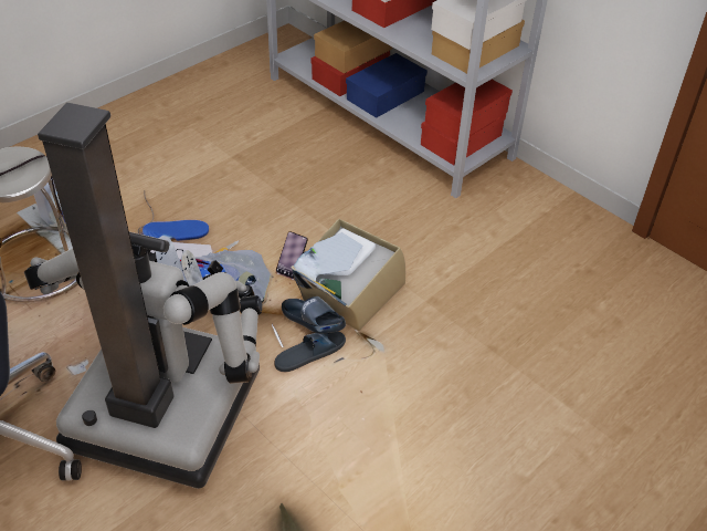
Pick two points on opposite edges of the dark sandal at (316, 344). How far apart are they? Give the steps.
True size: about 27.1 cm
Endpoints: (274, 363), (343, 334)
Apparent size = sqrt((343 - 274)^2 + (363 - 334)^2) = 75 px
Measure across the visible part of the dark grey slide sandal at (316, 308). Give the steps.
True size: about 11.7 cm
Endpoints: (306, 328), (322, 298)
Apparent size = sqrt((322 - 306)^2 + (328 - 298)^2) = 34 px
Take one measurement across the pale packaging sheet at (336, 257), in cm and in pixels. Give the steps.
True size: about 16.5 cm
Endpoints: (319, 242), (352, 271)
Apparent size = sqrt((352 - 319)^2 + (271 - 242)^2) = 44 px
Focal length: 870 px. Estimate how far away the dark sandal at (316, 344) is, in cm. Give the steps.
Distance = focal length * true size / apparent size = 870 * 27.1 / 75 = 314.4 cm
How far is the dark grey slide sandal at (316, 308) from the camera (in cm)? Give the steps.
Distance = focal length * true size / apparent size = 870 * 11.7 / 34 = 299.4 cm
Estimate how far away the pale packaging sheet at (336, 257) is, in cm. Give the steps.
Distance = focal length * true size / apparent size = 870 * 16.5 / 44 = 326.2 cm
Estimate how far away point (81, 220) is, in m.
2.026
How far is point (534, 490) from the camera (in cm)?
266.1
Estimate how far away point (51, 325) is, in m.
3.079
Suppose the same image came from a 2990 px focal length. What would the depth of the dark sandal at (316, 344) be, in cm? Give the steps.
Distance = focal length * true size / apparent size = 2990 * 27.1 / 75 = 1080.4 cm
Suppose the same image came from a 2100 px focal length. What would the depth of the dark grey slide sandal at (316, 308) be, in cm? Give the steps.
Distance = focal length * true size / apparent size = 2100 * 11.7 / 34 = 722.6 cm
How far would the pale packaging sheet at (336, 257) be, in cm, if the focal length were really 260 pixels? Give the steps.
Distance = focal length * true size / apparent size = 260 * 16.5 / 44 = 97.5 cm
